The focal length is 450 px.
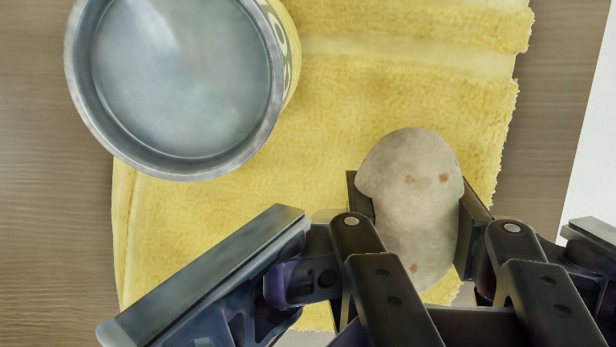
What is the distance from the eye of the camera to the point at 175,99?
0.461 feet

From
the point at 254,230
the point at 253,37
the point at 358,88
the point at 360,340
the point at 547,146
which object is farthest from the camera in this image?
the point at 547,146

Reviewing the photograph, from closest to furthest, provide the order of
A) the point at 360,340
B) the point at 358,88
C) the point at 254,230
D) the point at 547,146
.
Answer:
the point at 360,340 < the point at 254,230 < the point at 358,88 < the point at 547,146

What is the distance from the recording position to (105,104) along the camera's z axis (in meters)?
0.143

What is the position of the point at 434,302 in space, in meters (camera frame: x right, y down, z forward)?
(0.057, 0.058, 0.202)

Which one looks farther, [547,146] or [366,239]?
[547,146]

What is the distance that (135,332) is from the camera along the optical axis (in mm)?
76

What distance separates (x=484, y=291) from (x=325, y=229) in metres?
0.048

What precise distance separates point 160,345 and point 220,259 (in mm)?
22

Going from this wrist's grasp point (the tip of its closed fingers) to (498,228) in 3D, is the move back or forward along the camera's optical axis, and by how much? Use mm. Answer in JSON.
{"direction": "back", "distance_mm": 48}

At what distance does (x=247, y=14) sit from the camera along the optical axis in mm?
129

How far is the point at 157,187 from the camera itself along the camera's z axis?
20.3 cm

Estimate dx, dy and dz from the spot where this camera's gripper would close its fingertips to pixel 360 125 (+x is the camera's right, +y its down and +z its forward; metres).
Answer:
(-0.013, -0.028, 0.021)

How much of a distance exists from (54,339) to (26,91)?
0.483 feet

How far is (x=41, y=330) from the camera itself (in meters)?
0.260

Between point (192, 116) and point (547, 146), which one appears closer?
point (192, 116)

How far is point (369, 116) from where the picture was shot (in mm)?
187

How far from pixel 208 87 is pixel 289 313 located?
71 mm

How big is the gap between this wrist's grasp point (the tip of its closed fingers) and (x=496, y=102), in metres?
0.052

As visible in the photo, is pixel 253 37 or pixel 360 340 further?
pixel 253 37

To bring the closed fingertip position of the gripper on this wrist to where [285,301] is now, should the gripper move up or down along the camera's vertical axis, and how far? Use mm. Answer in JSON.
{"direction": "down", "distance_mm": 26}

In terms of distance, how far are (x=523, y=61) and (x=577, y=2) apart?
0.030m

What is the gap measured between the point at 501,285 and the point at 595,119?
97.5 centimetres

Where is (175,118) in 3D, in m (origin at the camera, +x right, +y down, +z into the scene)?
(-0.042, -0.018, 0.143)

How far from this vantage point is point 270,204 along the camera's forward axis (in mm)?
206

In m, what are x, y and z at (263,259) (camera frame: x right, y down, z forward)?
(-0.010, 0.020, 0.102)

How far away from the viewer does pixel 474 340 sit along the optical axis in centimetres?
8.5
